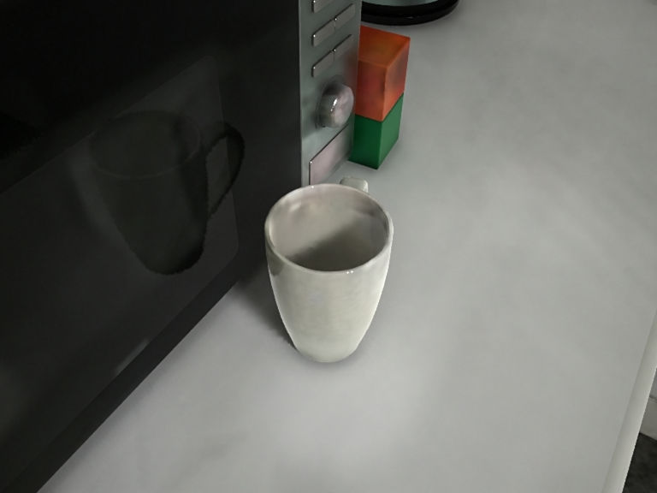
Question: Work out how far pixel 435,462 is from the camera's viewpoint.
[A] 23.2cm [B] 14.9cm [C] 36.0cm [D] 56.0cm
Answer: [C] 36.0cm

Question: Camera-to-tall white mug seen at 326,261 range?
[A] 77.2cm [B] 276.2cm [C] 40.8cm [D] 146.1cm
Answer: [C] 40.8cm

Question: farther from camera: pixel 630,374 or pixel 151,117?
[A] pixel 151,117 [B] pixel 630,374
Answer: [B] pixel 630,374

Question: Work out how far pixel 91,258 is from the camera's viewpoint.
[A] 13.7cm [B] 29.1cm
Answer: [B] 29.1cm

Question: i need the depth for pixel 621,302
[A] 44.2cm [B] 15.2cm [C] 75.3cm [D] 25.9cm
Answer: [A] 44.2cm

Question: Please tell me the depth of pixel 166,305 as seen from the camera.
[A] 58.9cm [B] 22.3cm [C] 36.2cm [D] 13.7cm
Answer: [C] 36.2cm

